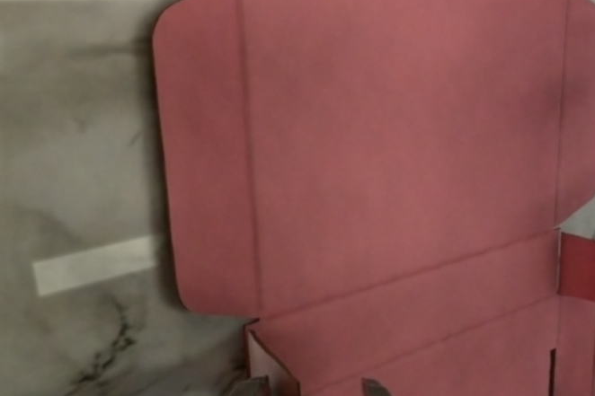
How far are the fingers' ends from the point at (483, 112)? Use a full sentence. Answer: Distance from the claw tips to the point at (483, 112) is estimated at 9.6 cm.
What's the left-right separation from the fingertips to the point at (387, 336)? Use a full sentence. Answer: The TCP must translate sideways to align with the point at (387, 336), by 1.7 cm to the right.
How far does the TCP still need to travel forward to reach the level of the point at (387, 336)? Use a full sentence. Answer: The approach depth from the fingertips to the point at (387, 336) is about 3.7 cm.
